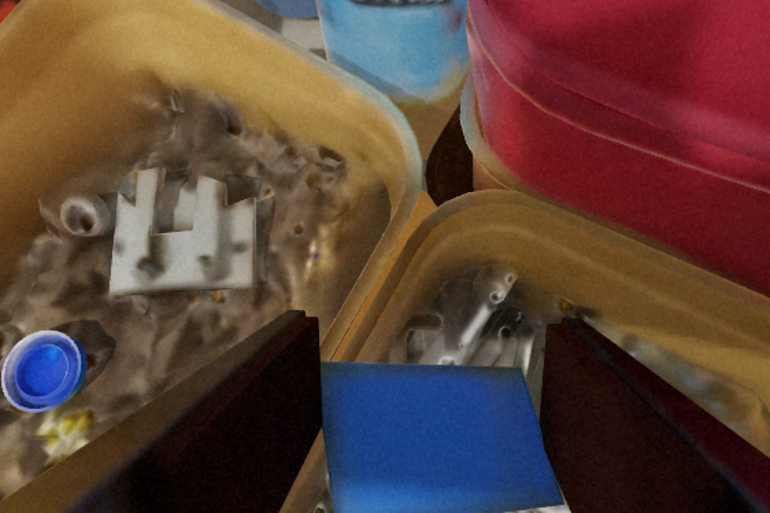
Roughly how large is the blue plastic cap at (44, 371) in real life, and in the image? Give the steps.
Physical size ~ 3.1 cm
Endpoints: (1, 371), (86, 371)
Size in pixels = 86 - 1 = 85 px
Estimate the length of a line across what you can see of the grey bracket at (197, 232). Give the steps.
Physical size ~ 5.6 cm
Endpoints: (115, 232), (256, 232)
Size in pixels = 256 - 115 = 141 px
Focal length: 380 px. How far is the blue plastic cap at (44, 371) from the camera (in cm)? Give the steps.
Distance = focal length * physical size / size in pixels = 380 * 3.1 / 85 = 13.9 cm
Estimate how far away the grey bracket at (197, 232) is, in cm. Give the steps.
Distance = focal length * physical size / size in pixels = 380 * 5.6 / 141 = 15.1 cm
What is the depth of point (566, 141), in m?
0.090
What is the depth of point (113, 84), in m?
0.166
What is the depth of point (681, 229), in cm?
10.5
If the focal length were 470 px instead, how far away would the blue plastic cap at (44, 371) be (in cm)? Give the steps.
Distance = focal length * physical size / size in pixels = 470 * 3.1 / 85 = 17.1 cm
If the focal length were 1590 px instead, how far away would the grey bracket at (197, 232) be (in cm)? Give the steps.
Distance = focal length * physical size / size in pixels = 1590 * 5.6 / 141 = 63.1 cm
